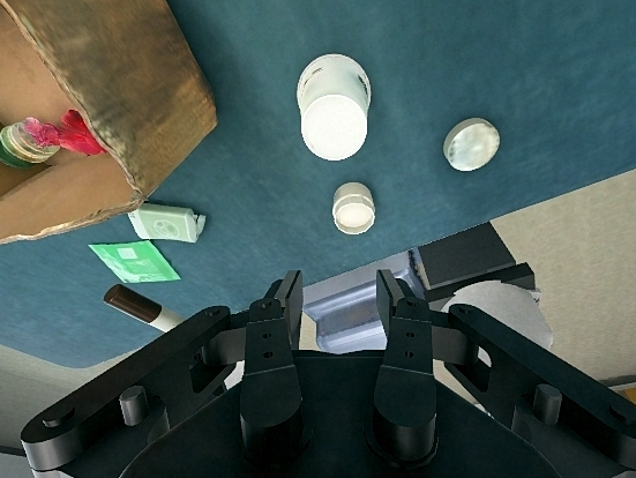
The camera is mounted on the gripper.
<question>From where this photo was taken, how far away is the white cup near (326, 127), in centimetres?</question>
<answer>22.4cm</answer>
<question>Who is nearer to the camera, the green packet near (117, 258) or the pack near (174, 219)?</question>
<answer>The pack</answer>
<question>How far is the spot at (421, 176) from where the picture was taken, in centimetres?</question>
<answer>33.8cm</answer>
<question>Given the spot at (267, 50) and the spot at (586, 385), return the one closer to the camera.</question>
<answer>The spot at (586, 385)</answer>
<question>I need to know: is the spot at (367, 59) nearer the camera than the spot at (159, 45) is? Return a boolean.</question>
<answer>False</answer>
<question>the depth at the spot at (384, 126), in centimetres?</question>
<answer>30.1cm</answer>
